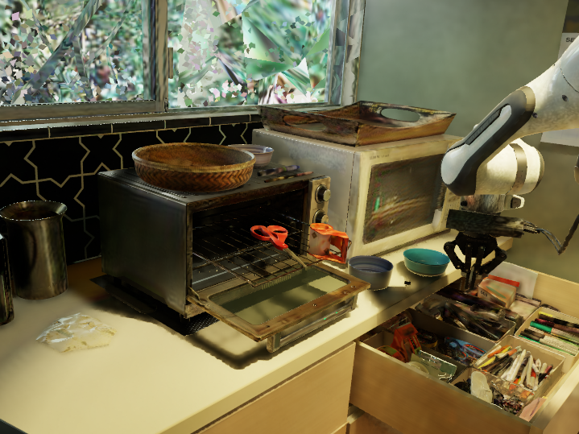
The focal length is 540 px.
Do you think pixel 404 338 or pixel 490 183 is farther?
pixel 404 338

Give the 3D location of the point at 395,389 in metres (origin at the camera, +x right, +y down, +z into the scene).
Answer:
(0.220, 0.357, 1.122)

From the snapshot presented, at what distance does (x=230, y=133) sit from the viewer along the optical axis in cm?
158.9

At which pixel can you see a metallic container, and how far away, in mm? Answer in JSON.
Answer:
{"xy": [33, 251], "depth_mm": 1084}

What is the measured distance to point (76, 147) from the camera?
4.078 feet

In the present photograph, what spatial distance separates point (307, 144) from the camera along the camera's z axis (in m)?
1.398

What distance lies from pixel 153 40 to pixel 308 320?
0.830 metres

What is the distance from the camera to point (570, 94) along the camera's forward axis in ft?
2.584

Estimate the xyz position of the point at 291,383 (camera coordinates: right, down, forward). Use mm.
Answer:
(3, 304, 984)

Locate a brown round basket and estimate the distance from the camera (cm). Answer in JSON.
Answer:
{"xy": [172, 163], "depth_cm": 119.8}

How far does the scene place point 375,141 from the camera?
4.574 ft

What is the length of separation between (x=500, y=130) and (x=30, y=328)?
0.909 meters

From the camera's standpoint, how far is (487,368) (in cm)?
128.6

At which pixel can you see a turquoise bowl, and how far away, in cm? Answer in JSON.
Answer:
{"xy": [422, 264], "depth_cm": 134.0}

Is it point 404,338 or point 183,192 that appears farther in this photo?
point 404,338

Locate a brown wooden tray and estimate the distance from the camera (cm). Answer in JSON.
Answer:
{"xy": [361, 129], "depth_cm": 131.3}

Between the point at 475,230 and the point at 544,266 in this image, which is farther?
the point at 544,266

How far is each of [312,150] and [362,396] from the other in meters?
0.608

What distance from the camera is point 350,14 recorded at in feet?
6.450

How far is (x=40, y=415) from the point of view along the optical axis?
780 mm

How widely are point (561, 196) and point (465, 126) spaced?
363 millimetres
